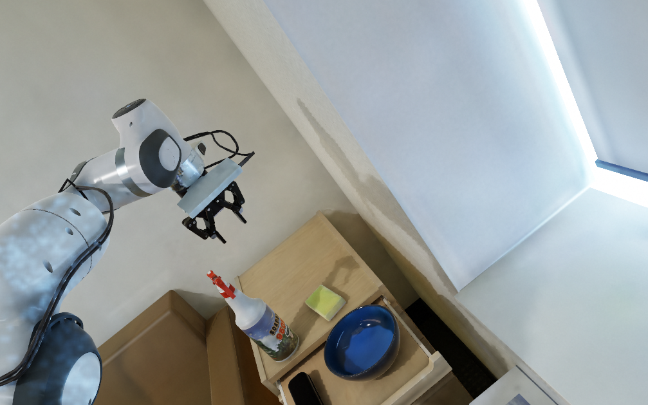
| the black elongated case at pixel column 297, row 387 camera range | 1067 millimetres. |
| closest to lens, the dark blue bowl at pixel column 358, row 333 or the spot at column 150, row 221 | The dark blue bowl at pixel column 358, row 333. |
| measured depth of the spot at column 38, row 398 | 436 millimetres. |
